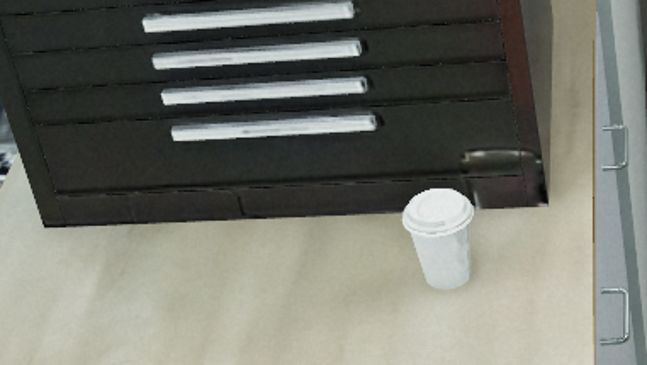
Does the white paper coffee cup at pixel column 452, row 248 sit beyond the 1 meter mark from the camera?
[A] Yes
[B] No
A
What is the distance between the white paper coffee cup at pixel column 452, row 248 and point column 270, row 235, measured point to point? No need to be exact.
0.3 meters
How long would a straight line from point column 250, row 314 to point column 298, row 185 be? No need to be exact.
0.2 meters
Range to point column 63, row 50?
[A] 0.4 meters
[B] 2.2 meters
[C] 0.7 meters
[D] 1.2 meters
B
